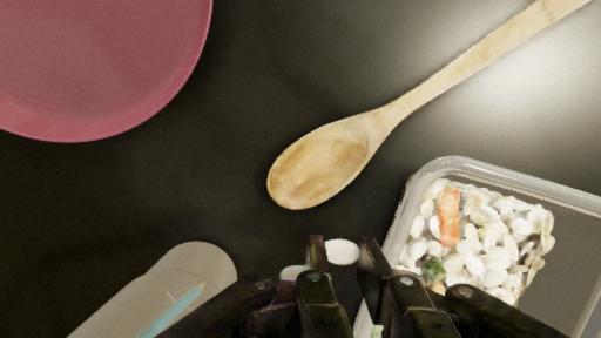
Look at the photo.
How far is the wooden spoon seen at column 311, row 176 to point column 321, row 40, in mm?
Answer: 90 millimetres
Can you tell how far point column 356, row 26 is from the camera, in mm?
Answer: 224 millimetres
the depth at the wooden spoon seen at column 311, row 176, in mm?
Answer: 236 millimetres
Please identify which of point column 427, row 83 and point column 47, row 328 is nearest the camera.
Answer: point column 427, row 83
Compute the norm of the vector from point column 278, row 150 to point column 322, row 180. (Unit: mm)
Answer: 36 millimetres
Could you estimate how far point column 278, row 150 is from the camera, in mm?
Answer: 240 millimetres
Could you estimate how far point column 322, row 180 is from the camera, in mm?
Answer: 236 millimetres
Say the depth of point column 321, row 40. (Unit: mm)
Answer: 225 millimetres
